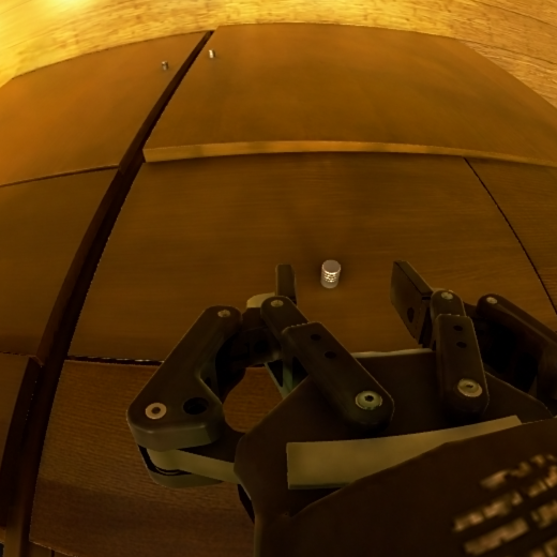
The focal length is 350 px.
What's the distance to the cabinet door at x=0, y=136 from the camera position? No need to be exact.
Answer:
~44 centimetres
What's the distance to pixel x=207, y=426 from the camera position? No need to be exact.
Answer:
~7 centimetres
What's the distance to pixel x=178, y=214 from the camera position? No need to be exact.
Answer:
~28 centimetres
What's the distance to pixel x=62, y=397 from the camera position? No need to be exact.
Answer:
~18 centimetres
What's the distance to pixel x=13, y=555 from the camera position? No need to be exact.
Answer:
~12 centimetres
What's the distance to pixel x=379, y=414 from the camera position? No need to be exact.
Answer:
~7 centimetres
